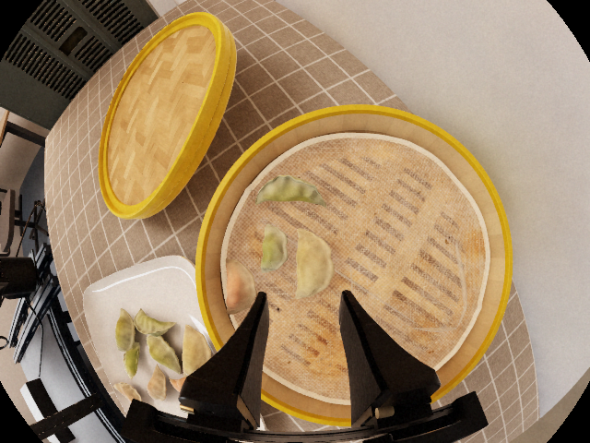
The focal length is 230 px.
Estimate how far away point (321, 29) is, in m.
0.259
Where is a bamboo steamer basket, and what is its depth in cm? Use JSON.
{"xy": [421, 137], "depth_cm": 17.4}
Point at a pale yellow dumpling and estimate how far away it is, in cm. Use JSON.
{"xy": [308, 274], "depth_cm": 16.6}
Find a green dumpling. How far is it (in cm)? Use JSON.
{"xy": [123, 341], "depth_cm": 20.7}
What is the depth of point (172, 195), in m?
0.188
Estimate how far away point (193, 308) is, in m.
0.220
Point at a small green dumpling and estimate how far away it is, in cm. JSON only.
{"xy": [135, 352], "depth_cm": 21.4}
